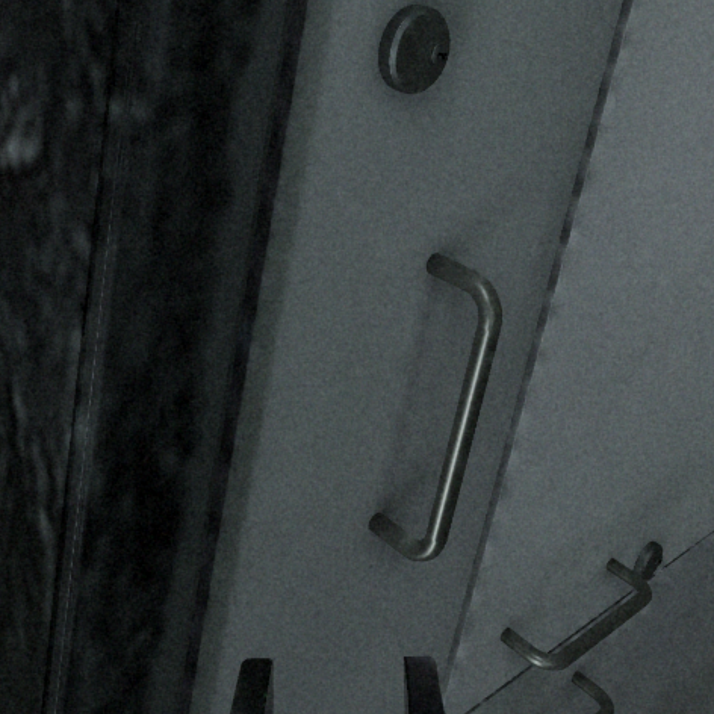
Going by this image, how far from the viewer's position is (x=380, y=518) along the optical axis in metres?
0.344

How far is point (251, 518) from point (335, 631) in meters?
0.088

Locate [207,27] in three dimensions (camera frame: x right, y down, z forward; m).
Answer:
(-0.032, -0.071, 0.191)

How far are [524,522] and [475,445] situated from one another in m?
0.077

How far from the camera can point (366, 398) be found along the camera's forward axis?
31.1cm

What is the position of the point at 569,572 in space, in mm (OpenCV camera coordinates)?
(112, 111, 507)

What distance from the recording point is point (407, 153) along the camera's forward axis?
272 millimetres

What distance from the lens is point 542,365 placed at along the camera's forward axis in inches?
15.25

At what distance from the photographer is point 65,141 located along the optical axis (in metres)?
0.204

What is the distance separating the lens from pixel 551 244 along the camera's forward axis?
356mm

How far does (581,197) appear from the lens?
353mm

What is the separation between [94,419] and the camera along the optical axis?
222 millimetres

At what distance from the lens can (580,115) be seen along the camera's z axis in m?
0.331

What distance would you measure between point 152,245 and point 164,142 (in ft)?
0.080

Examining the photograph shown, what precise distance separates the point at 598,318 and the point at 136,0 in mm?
278

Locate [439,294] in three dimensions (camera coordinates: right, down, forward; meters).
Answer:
(0.028, -0.022, 0.316)
